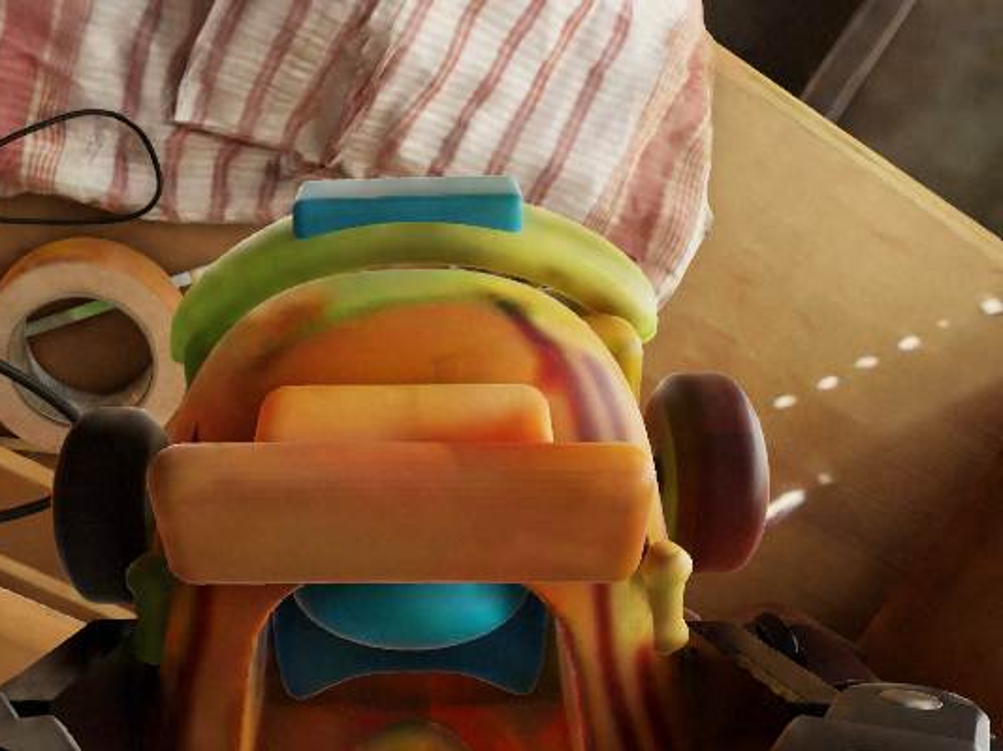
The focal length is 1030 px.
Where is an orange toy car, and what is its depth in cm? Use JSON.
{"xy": [445, 573], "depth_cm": 9.8}
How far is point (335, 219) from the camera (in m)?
0.126
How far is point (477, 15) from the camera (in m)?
0.522
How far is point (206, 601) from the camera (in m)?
0.115
